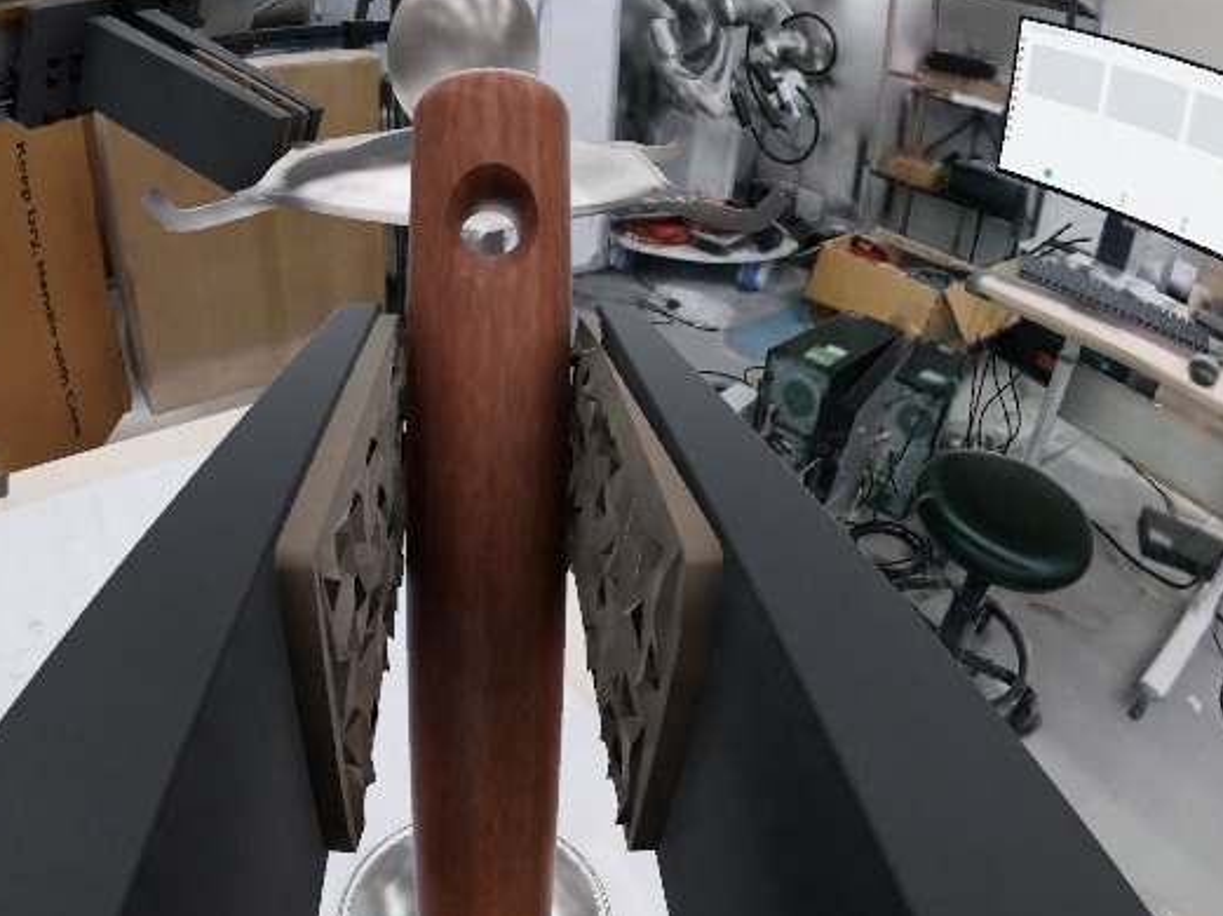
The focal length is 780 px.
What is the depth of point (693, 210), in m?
0.145
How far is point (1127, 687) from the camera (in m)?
1.157
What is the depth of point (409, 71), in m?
0.143
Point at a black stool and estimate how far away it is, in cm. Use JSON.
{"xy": [1015, 548], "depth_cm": 91.9}
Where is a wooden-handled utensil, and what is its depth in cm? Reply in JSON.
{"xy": [470, 130], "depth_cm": 7.1}
